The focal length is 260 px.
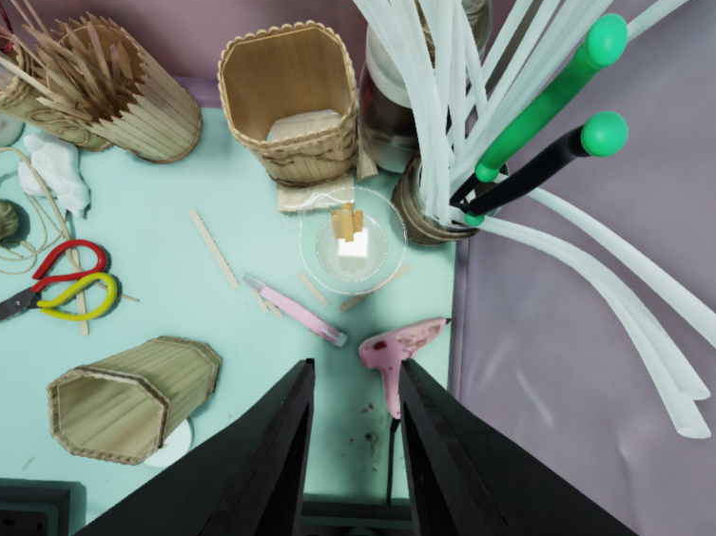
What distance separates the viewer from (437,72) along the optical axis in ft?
0.432

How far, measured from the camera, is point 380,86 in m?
0.205

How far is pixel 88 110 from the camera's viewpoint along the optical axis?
250 millimetres

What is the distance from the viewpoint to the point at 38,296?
13.34 inches

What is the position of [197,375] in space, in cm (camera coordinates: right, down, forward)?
(-18.3, 12.2, 29.1)

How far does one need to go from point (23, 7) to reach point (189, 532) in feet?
1.566

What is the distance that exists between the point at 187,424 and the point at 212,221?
26.9 centimetres

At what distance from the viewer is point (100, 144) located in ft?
1.074

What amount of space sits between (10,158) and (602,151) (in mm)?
608

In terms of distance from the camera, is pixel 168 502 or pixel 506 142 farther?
pixel 506 142

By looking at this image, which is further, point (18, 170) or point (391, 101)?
point (18, 170)

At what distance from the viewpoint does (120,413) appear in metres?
0.292

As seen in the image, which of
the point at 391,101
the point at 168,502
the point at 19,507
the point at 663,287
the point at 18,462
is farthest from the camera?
the point at 18,462

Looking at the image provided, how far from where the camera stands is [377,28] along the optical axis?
0.422 feet

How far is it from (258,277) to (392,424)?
10.18 inches

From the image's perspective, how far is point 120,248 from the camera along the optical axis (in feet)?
1.114

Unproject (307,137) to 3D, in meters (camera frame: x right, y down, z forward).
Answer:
(-0.040, -0.103, 0.203)
